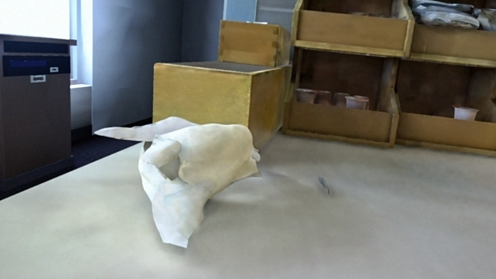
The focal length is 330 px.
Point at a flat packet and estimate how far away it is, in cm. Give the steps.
Pixel: (465, 18)
Endpoints: (421, 16), (478, 22)
Apparent span = sqrt((478 - 421)**2 + (22 - 16)**2) = 57 px
Physical span ~ 7.9 cm
Depth = focal length * physical span / apparent span = 330 * 7.9 / 57 = 45.7 cm
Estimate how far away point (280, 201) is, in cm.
27.7
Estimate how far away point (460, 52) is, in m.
0.480
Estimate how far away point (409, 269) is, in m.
0.203
